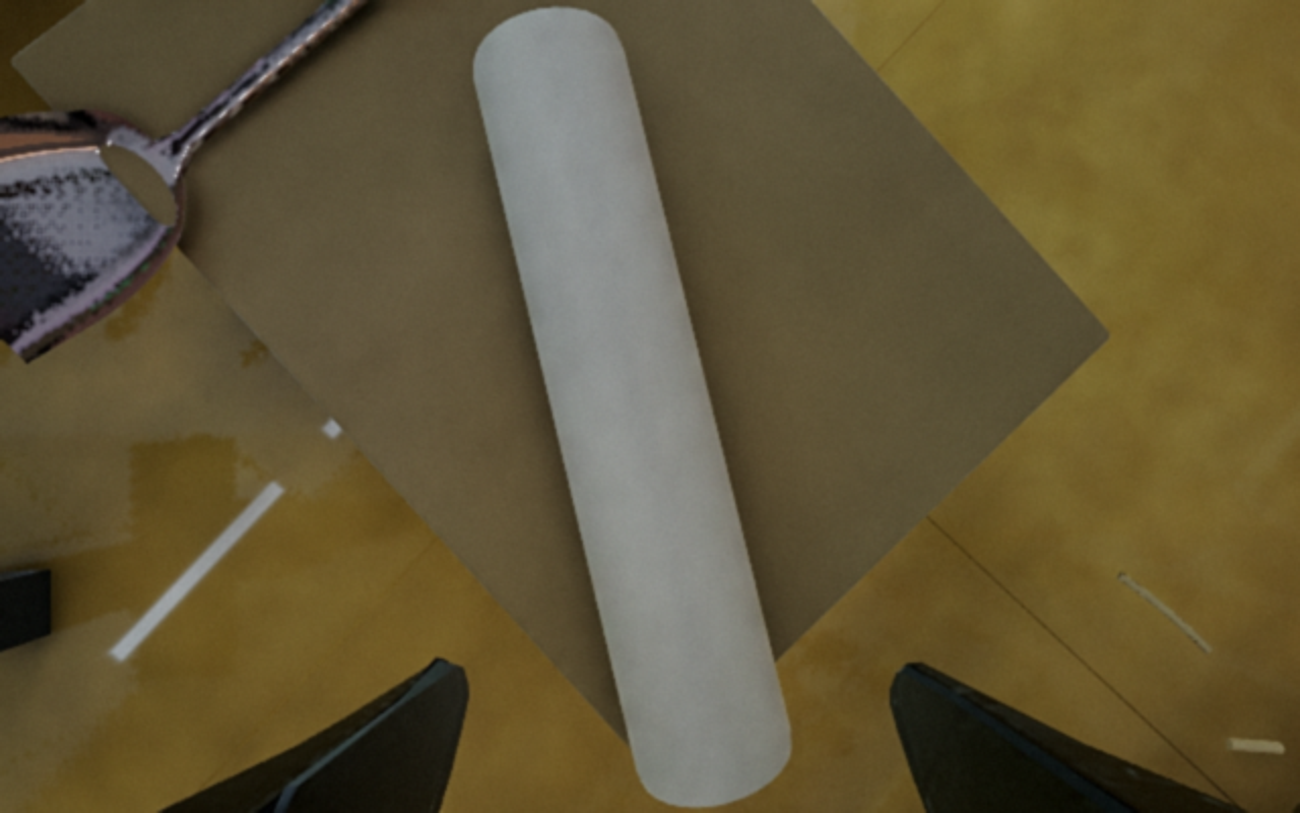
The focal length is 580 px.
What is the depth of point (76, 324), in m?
0.231
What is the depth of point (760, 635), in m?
0.212
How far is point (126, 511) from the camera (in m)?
0.382
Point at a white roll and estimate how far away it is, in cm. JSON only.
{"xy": [683, 706], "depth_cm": 19.6}
